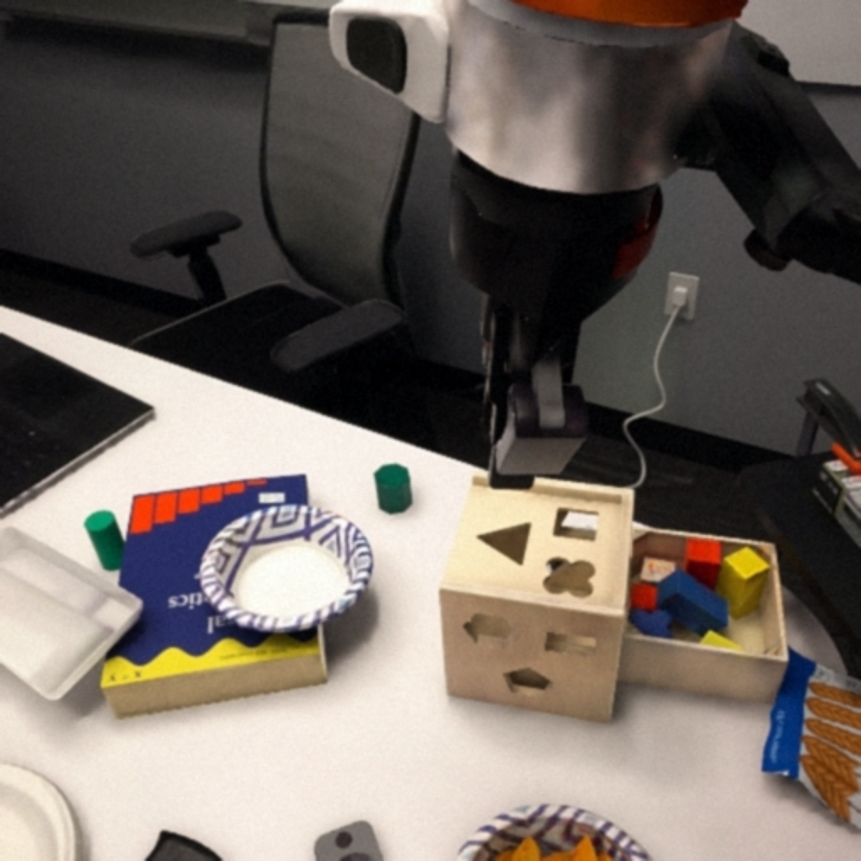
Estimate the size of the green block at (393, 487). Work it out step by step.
Actual size ~ 5.2 cm
Edge pixels: (390, 464), (397, 512)
Size in the image = sqrt((397 - 390)**2 + (512 - 464)**2) = 49 px
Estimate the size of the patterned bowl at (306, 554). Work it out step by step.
Actual size ~ 15.1 cm
Edge pixels: (200, 568), (371, 568)
Size in the image = 371 - 200 = 171 px
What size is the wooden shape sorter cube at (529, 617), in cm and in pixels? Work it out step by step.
Actual size ~ 19.3 cm
Edge pixels: (519, 707), (547, 479)
Size in the image = sqrt((547 - 519)**2 + (707 - 479)**2) = 230 px
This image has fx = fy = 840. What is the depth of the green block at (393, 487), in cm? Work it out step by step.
Depth = focal length * actual size / size in the image = 840 * 5.2 / 49 = 89.1 cm
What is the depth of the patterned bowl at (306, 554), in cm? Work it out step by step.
Depth = focal length * actual size / size in the image = 840 * 15.1 / 171 = 74.2 cm
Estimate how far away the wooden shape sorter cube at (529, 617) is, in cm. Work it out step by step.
Depth = focal length * actual size / size in the image = 840 * 19.3 / 230 = 70.5 cm
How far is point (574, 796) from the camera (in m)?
0.654
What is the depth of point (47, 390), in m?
1.104
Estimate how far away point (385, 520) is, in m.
0.903
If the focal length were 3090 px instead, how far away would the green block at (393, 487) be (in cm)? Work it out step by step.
Depth = focal length * actual size / size in the image = 3090 * 5.2 / 49 = 327.9 cm
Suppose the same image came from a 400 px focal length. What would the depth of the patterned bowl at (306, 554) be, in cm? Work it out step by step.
Depth = focal length * actual size / size in the image = 400 * 15.1 / 171 = 35.3 cm
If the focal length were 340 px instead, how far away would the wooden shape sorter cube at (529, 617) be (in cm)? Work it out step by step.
Depth = focal length * actual size / size in the image = 340 * 19.3 / 230 = 28.5 cm
